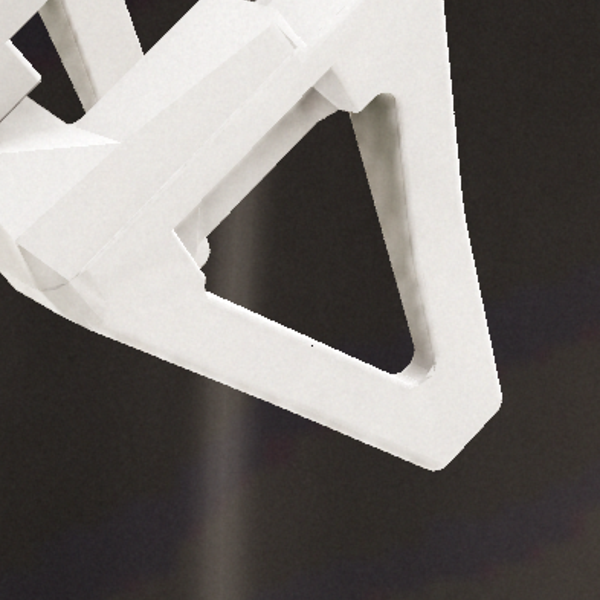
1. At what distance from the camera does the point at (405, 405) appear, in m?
0.49 meters
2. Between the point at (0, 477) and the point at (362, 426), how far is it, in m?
1.14 meters
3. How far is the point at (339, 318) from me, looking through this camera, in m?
1.68 meters
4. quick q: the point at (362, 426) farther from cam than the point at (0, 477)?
no
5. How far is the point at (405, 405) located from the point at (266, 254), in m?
1.16 meters
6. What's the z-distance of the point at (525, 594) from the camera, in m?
1.73 meters
